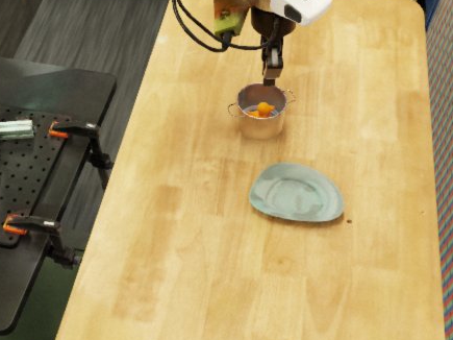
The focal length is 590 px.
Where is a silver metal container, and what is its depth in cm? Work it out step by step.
Position in the image: (252, 97)
Edge pixels: (236, 99), (283, 120)
Span in pixels = sqrt((283 - 236)**2 + (120 - 99)**2) = 51 px
True span ~ 9.8 cm
Distance from the camera = focal length * true span / span in pixels = 590 * 9.8 / 51 = 113.4 cm
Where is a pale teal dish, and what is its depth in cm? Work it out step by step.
Position in the image: (305, 186)
Edge pixels: (253, 183), (344, 202)
Span in pixels = sqrt((344 - 253)**2 + (202 - 183)**2) = 93 px
True span ~ 16.5 cm
Distance from the camera = focal length * true span / span in pixels = 590 * 16.5 / 93 = 104.7 cm
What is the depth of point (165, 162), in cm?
112.0
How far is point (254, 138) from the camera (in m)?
1.145
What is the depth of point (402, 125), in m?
1.175
